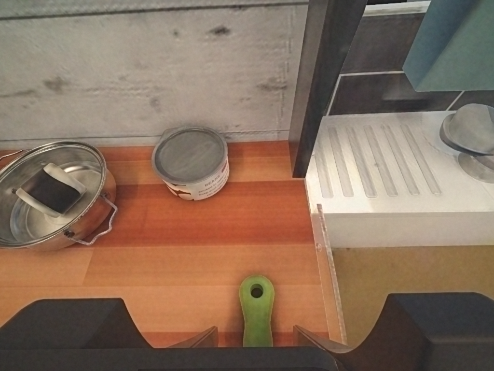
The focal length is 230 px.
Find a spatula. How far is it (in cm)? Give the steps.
Position in the image: (260, 308)
Edges: (242, 310), (271, 310)
Size in the image = 271 - 242 = 29 px
Physical size ~ 1.9 cm
Distance from the camera = focal length * physical size / size in the image = 230 * 1.9 / 29 = 15.1 cm
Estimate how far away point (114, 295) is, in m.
0.170
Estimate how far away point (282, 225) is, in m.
0.192
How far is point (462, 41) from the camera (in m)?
0.150
